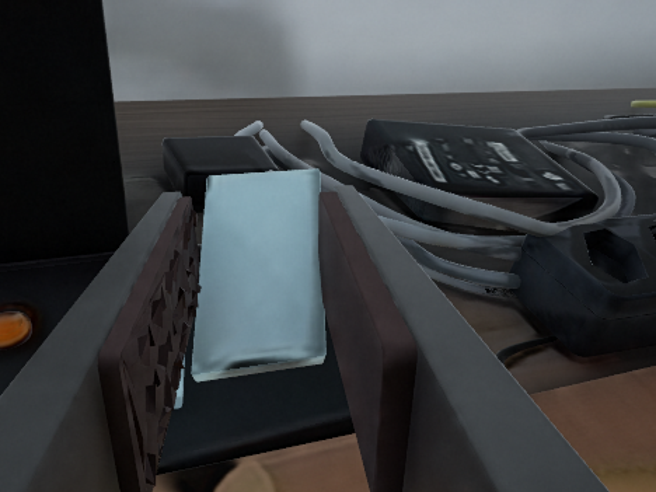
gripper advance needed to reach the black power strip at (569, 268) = 7 cm
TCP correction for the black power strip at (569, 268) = Right by 11 cm; down by 4 cm
